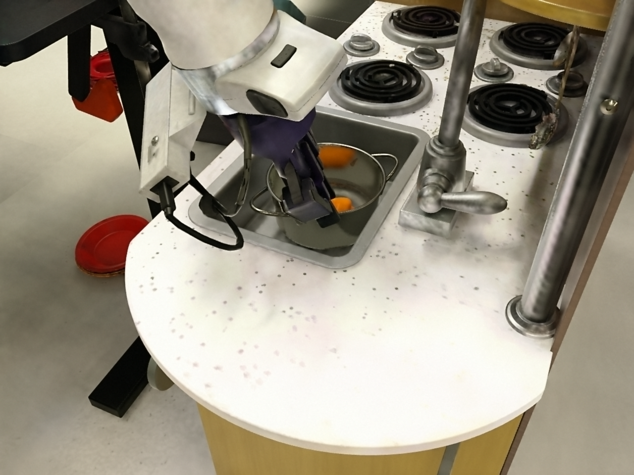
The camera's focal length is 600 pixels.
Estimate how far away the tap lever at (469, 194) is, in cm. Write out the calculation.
True size: about 7.2 cm
Opposite edges: (418, 193), (501, 196)
Size in pixels = sqrt((501 - 418)^2 + (196 - 193)^2) = 83 px
Distance from the camera = focal length * true size / size in pixels = 600 * 7.2 / 83 = 52.0 cm
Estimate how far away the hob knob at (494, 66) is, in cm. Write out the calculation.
True size: about 3.5 cm
Opposite edges: (481, 66), (508, 66)
Size in pixels = 508 - 481 = 27 px
Distance from the camera = focal length * true size / size in pixels = 600 * 3.5 / 27 = 77.8 cm
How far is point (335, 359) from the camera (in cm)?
47.0
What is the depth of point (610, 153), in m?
0.377
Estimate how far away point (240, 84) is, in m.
0.417
